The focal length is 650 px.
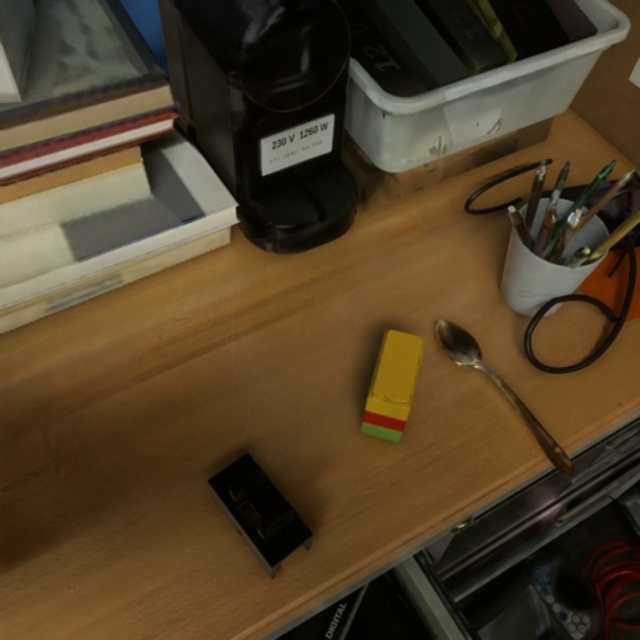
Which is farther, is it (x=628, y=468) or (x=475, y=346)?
(x=628, y=468)

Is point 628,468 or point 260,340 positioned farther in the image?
point 628,468

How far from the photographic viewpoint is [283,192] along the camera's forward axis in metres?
0.601

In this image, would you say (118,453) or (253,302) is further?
(253,302)

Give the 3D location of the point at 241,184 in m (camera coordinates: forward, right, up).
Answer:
(0.581, -0.070, 0.121)

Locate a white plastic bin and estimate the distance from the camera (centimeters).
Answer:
(453, 114), 57.9 centimeters

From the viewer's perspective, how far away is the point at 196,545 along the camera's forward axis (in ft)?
1.520

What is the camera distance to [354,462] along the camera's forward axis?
0.504m

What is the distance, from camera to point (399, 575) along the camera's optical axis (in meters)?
0.580

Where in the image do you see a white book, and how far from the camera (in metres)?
(174, 161), 0.606 metres

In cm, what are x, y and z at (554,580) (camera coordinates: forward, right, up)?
(127.7, 45.9, -51.0)

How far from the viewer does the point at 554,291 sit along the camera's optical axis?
0.545 m

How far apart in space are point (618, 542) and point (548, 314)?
1058 mm

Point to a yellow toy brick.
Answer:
(383, 397)

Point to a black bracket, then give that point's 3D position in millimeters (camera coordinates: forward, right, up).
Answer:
(290, 534), at (440, -20, -144)

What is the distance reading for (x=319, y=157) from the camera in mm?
608

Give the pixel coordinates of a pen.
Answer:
[572, 220]

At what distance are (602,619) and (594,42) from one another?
107.2cm

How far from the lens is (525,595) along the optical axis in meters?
1.278

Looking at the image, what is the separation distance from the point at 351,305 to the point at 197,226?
0.153 m

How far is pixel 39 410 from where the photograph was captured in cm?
51.8

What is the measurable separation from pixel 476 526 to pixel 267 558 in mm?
231
